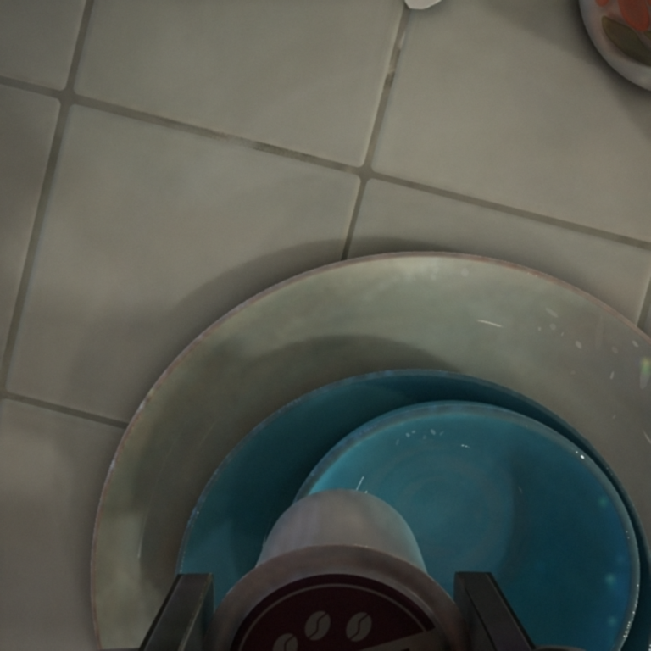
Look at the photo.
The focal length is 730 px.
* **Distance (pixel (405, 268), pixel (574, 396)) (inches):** 3.1
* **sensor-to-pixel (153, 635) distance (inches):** 4.7
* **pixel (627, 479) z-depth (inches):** 10.3
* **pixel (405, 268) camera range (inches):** 9.5
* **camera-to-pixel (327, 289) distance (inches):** 9.6
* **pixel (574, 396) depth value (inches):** 10.2
